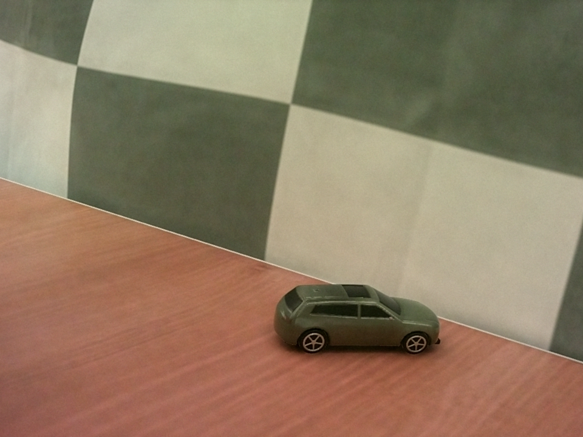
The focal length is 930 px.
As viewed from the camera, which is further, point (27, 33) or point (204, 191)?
point (27, 33)

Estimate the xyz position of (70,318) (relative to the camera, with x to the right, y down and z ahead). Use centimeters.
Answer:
(-9.0, 4.1, 38.2)

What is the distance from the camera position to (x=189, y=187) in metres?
0.51

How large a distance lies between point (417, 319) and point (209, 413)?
0.10m

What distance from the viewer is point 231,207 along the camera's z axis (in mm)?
492

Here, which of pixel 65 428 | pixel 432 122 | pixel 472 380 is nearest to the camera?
pixel 65 428

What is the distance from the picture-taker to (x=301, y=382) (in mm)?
343

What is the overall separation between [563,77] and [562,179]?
0.04 m

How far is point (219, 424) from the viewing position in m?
0.31

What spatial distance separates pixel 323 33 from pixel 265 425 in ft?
0.72

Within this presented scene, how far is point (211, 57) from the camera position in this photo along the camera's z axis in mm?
496

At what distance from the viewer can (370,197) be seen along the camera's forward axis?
0.44 m

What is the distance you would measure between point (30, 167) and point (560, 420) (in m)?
0.39

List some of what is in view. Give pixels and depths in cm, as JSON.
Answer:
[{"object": "toy car", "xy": [321, 321], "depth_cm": 36.4}]

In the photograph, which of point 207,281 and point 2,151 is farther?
point 2,151

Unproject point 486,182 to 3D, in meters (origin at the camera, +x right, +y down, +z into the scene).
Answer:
(0.086, -0.016, 0.413)

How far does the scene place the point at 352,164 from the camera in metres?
0.45

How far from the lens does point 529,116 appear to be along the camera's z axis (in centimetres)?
40.1
